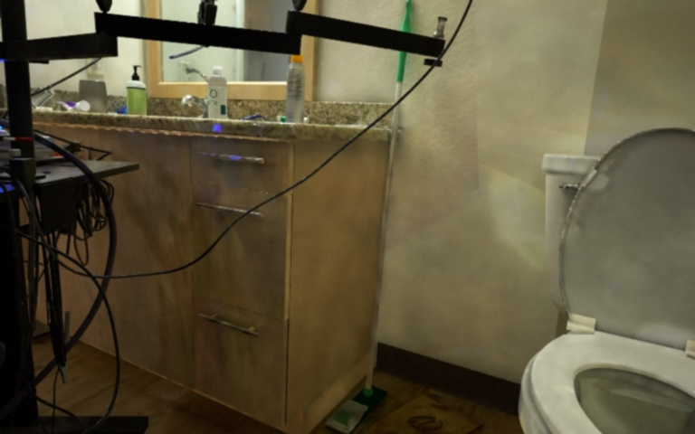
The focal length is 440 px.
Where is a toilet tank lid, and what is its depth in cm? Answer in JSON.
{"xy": [584, 162], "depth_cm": 97.3}
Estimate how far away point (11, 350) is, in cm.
105.2
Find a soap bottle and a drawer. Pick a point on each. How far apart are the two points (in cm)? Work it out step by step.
Soap bottle: pixel (134, 99), depth ~ 164.9 cm
Drawer: pixel (243, 165), depth ~ 103.2 cm
Offset across the image ~ 63.6 cm
Depth offset = 164.9 - 103.2 = 61.7 cm
Distance = sqrt(offset across the image**2 + depth offset**2) = sqrt(63.6**2 + 61.7**2) = 88.6 cm
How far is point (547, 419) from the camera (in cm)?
66.5
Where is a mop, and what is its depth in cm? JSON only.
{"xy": [337, 420], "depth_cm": 125.4}
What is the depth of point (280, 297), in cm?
103.7
